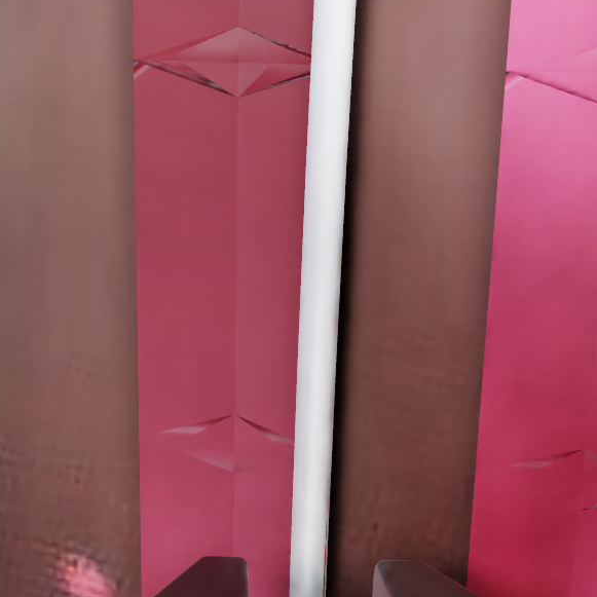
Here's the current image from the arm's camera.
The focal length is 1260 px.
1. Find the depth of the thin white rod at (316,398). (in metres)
0.114 m.
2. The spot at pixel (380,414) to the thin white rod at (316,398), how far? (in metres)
0.007 m.
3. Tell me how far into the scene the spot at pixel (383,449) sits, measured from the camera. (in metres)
0.119 m.
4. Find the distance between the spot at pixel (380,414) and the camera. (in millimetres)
118 mm.
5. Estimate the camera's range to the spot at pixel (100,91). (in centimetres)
11.5 cm.
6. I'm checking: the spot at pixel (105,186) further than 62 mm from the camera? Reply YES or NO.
YES.
